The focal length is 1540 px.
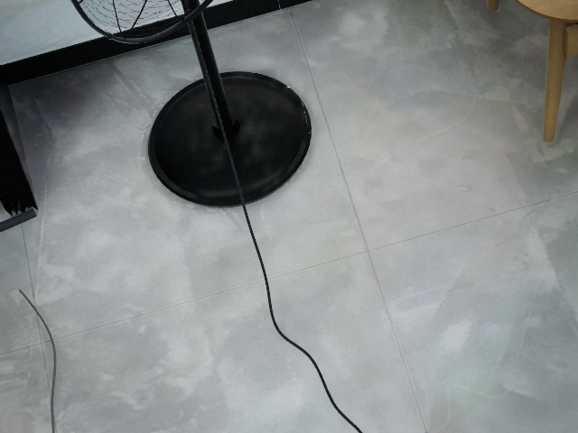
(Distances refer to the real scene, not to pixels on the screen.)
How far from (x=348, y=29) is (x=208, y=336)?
95.3 cm

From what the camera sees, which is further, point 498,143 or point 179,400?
point 498,143

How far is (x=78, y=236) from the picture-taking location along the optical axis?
149.22 inches

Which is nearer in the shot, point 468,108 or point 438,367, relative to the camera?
point 438,367

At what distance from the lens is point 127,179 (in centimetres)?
386.5

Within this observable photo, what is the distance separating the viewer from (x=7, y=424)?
3530 millimetres

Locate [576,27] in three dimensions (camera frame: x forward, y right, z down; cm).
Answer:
(341.1, 63.5, -41.8)

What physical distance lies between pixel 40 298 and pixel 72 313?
0.098m

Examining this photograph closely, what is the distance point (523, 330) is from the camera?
3.472m

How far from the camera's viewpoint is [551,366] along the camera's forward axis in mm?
3413

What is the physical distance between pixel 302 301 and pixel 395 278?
0.733ft

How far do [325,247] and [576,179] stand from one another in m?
0.618

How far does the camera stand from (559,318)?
3475mm

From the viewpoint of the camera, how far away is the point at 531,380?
11.161 feet

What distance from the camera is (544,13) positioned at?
3389 mm

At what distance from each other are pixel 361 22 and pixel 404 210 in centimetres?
60.7

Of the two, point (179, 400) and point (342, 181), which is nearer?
point (179, 400)

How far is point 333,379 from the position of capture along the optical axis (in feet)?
11.396

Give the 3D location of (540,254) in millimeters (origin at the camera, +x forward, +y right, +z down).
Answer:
(3573, 582, 89)

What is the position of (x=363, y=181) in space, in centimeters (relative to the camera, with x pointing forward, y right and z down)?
(375.8, 18.1, -8.5)

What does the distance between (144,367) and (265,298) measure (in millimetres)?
326
